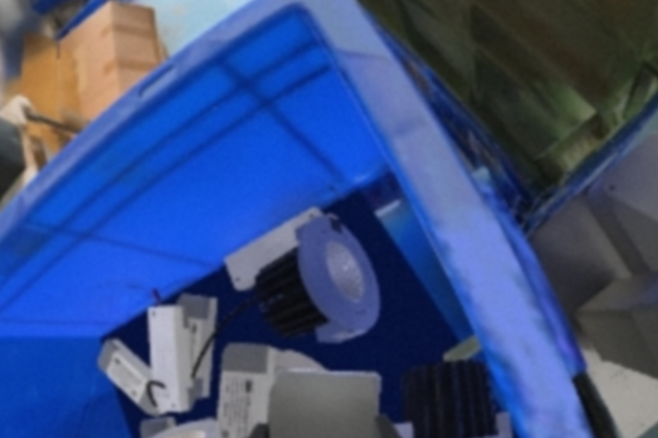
Distance from the claw tips to the led light near (301,303) is estimated at 0.181 meters.
